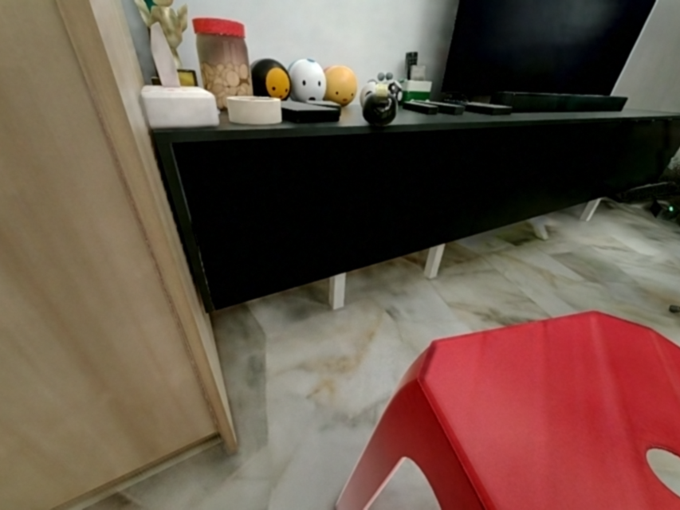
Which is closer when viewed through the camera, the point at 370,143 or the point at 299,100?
the point at 370,143

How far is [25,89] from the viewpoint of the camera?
0.21m

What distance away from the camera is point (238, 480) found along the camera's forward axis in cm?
53.1

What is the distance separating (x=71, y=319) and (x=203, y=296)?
0.841 ft

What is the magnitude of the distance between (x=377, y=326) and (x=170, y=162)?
68.9cm

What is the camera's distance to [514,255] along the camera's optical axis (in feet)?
4.21

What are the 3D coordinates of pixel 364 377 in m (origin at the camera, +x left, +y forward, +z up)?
(-0.063, 0.725, -0.318)

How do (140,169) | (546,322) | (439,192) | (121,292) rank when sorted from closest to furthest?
1. (140,169)
2. (546,322)
3. (121,292)
4. (439,192)

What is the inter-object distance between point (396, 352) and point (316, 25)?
3.169 feet

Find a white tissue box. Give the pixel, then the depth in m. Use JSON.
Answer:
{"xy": [179, 109], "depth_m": 0.406}

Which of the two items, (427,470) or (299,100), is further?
(299,100)

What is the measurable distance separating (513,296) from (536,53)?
93.9 centimetres

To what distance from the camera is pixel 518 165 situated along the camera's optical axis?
863mm

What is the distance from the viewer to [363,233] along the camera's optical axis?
2.251 ft

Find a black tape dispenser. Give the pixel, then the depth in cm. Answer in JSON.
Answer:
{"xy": [374, 110], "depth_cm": 53.1}

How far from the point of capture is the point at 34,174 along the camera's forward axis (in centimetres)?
23.4

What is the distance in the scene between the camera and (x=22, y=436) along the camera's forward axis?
1.115 feet

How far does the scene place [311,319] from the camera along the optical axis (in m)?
0.89

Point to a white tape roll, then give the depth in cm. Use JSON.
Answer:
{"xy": [254, 109], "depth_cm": 47.3}

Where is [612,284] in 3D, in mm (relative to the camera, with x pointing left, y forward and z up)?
(-1092, 1119, -121)
